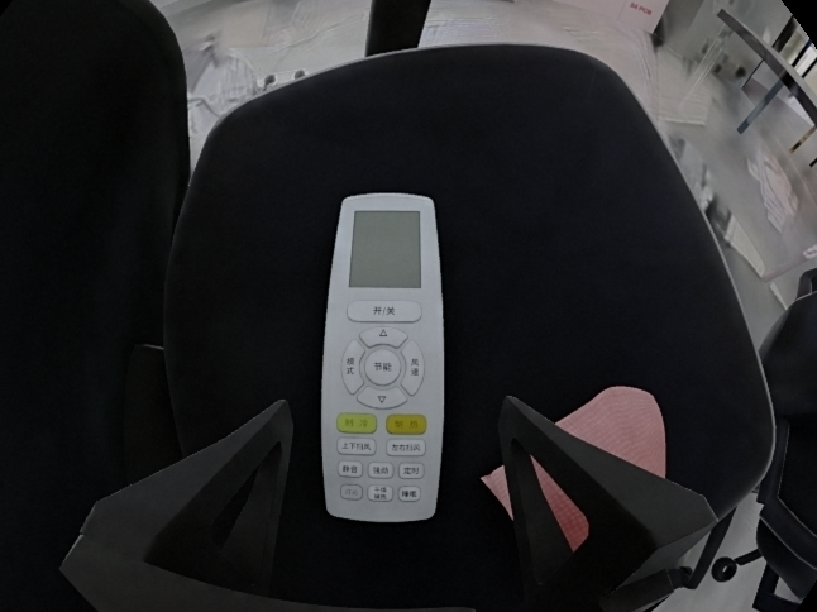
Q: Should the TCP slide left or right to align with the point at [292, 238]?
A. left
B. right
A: A. left
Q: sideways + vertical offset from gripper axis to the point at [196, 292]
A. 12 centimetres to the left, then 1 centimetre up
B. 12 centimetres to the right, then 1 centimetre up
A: A. 12 centimetres to the left, then 1 centimetre up
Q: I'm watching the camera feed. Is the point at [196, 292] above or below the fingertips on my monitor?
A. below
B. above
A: B. above
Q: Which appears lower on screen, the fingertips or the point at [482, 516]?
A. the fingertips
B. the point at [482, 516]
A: B. the point at [482, 516]
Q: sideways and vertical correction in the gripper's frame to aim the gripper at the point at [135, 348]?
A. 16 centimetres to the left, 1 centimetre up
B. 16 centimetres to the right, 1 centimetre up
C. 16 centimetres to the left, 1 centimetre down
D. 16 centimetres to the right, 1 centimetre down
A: C. 16 centimetres to the left, 1 centimetre down
